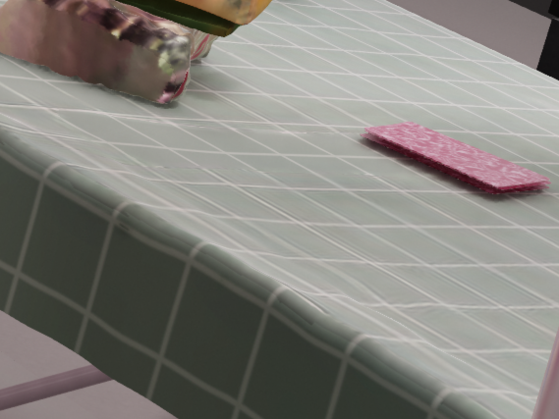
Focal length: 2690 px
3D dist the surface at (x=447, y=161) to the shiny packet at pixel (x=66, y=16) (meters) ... 0.2
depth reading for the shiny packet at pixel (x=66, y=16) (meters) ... 1.3
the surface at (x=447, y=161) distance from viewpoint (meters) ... 1.4
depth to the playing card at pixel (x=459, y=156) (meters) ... 1.4
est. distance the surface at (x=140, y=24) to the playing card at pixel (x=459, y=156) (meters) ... 0.2
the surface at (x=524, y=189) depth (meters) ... 1.4
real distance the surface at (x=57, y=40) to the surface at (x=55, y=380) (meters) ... 1.3
